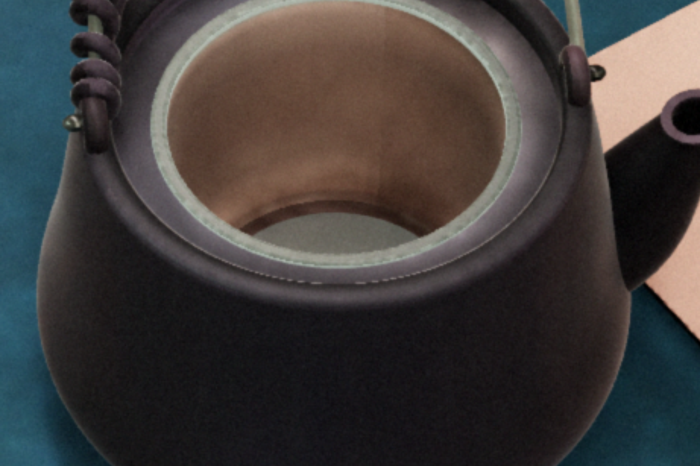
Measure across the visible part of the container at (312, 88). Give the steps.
Physical span ≈ 5.8 cm
Opposite edges: (150, 126), (521, 126)
Apparent span = 521 - 150 = 371 px
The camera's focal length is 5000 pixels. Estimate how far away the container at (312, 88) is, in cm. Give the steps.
Distance = focal length · physical span / apparent span = 5000 · 5.8 / 371 = 78.2 cm
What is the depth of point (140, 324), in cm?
76.9
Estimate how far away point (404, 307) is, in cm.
75.6
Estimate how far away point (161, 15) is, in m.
0.79
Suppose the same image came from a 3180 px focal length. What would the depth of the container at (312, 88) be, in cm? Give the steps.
Distance = focal length · physical span / apparent span = 3180 · 5.8 / 371 = 49.7 cm
